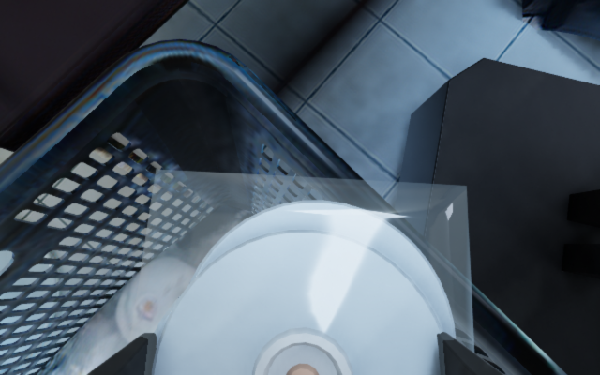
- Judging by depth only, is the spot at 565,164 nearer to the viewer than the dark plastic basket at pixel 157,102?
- no
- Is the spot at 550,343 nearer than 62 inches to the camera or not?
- yes
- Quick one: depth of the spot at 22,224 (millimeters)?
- 228 millimeters
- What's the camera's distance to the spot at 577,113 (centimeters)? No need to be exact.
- 78 centimeters
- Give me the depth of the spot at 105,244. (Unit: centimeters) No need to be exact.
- 32 centimeters
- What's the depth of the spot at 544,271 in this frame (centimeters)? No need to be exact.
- 73 centimeters
